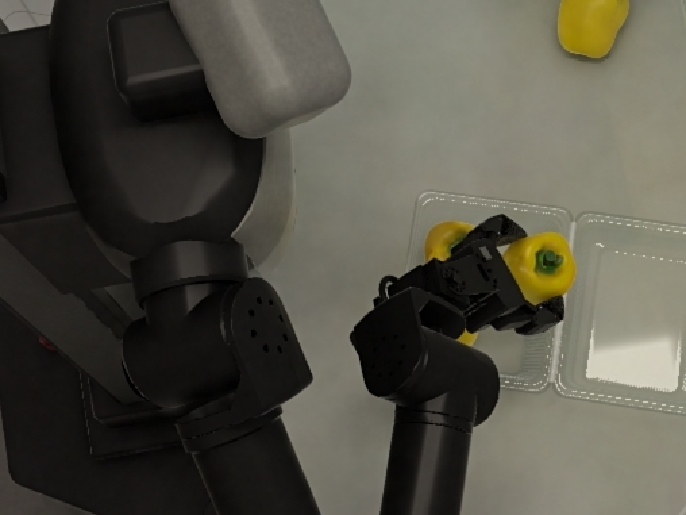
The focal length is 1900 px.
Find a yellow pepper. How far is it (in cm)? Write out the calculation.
Position in the image: (594, 8)
Edge pixels: (560, 3), (617, 31)
Span in the image = sqrt((617 - 560)^2 + (31 - 3)^2) = 64 px
Actual span ≈ 7.4 cm
Distance = focal length * actual span / span in the image = 1900 * 7.4 / 64 = 219.7 cm
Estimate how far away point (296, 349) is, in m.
1.66
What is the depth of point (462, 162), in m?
2.26
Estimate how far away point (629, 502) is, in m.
2.16
